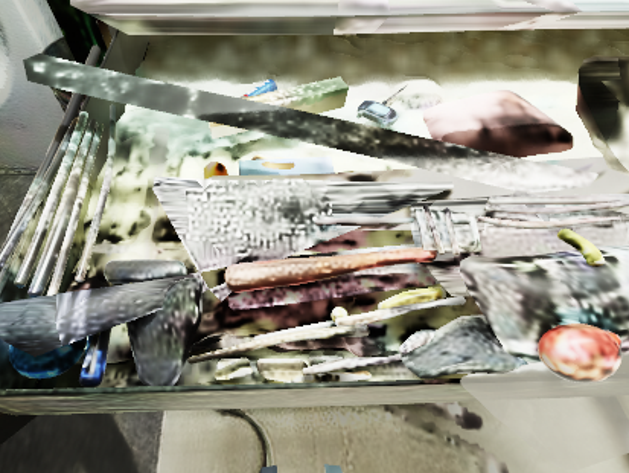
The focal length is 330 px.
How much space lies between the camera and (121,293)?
5.69 inches

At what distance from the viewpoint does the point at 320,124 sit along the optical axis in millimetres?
202

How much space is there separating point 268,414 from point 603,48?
0.87 meters

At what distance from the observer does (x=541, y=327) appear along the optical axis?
0.513ft

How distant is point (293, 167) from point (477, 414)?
2.999 ft

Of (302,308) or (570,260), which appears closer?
(570,260)

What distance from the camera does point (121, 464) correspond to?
667 millimetres

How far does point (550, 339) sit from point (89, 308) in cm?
19.7

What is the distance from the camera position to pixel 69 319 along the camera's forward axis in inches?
5.03

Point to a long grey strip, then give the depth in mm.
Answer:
[507,199], 197 mm

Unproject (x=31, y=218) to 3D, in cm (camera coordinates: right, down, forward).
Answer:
(-16.0, -1.0, 16.4)

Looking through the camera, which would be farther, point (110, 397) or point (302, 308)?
point (302, 308)

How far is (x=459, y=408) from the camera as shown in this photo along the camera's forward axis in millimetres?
883

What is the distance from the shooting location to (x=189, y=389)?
5.11 inches

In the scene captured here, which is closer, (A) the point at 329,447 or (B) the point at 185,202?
(B) the point at 185,202

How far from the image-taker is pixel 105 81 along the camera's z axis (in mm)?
192

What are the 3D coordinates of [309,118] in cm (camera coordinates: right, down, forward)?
(-0.6, -6.9, 20.3)

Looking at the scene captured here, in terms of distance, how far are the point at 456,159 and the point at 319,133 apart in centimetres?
8.0
